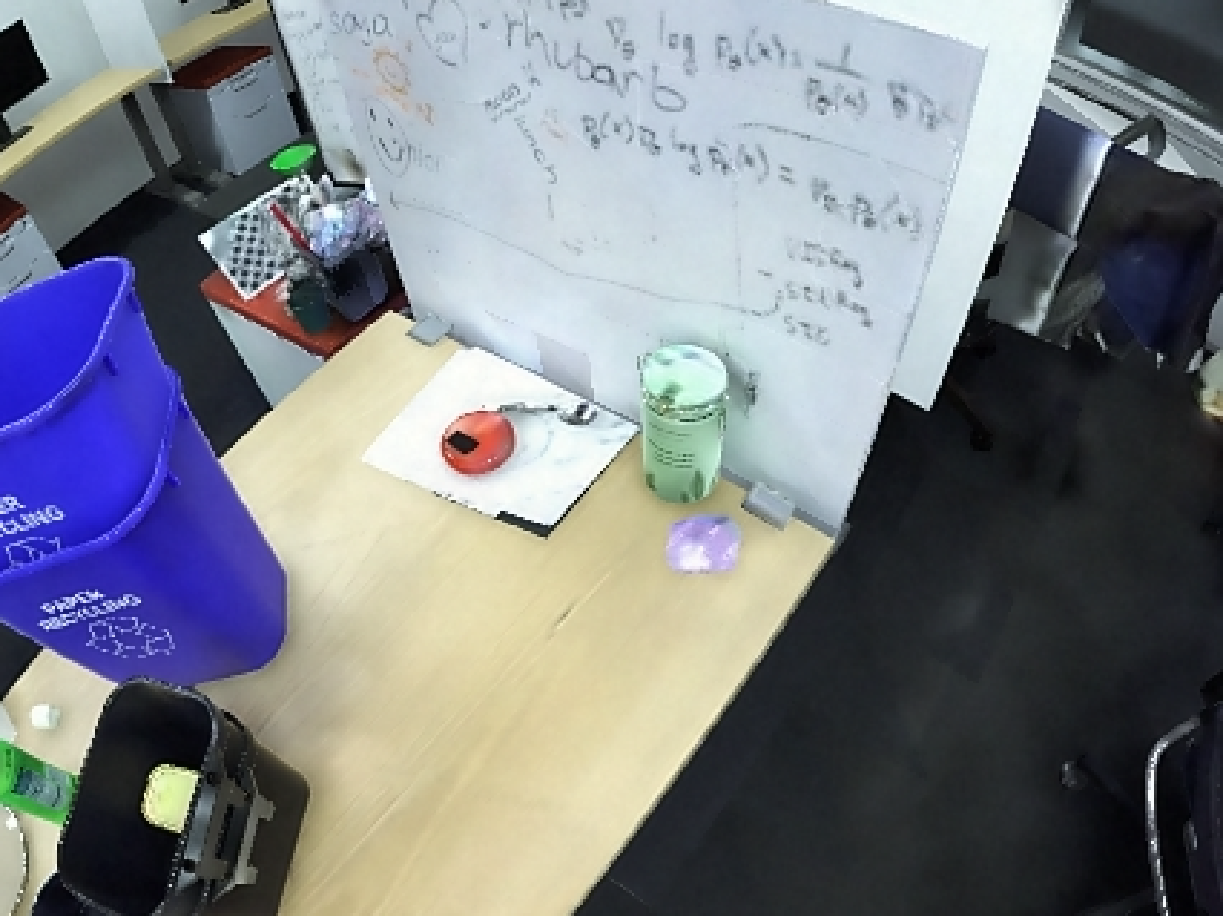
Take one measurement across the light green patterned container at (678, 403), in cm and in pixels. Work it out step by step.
Actual size ≈ 8.4 cm
Opposite edges: (643, 425), (725, 421)
Size in the image = √((725 - 643)² + (425 - 421)²) = 82 px
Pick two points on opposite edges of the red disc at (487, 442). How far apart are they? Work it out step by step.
Actual size ≈ 9.1 cm
Opposite edges: (442, 442), (516, 442)
Size in the image = 516 - 442 = 74 px
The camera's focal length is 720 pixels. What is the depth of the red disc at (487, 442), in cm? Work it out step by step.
Depth = focal length × actual size / size in the image = 720 × 9.1 / 74 = 88.5 cm
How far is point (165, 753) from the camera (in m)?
0.56
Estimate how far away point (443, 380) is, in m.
0.93
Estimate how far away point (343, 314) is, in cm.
128.5
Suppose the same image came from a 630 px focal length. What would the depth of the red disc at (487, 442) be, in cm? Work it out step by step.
Depth = focal length × actual size / size in the image = 630 × 9.1 / 74 = 77.5 cm
